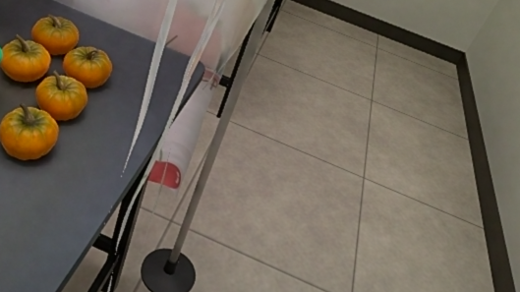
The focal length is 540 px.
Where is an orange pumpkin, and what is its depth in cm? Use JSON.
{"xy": [24, 133], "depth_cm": 73.4}
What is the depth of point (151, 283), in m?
1.491
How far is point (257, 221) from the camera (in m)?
1.793
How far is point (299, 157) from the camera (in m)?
2.123
